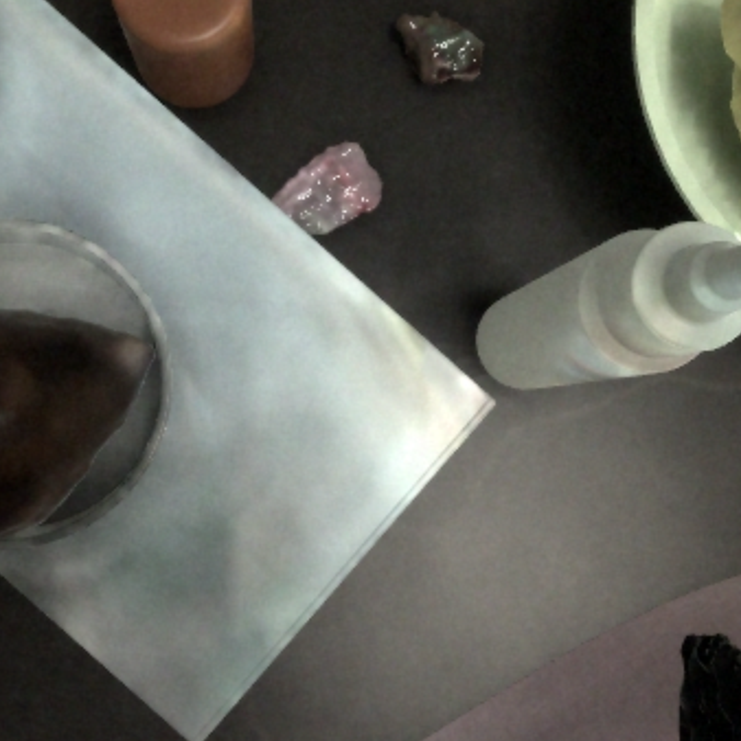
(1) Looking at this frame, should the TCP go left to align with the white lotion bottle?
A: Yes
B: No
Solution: B
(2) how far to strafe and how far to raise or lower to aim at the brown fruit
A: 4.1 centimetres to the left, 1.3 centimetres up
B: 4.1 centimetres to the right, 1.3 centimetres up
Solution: A
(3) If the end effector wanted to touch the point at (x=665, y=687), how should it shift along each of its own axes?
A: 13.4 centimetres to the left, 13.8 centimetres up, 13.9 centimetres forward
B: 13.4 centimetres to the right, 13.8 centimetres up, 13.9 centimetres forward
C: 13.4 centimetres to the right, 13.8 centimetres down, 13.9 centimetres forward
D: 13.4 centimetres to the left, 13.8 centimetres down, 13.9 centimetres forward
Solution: C
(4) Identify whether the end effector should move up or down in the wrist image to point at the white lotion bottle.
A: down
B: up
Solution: B
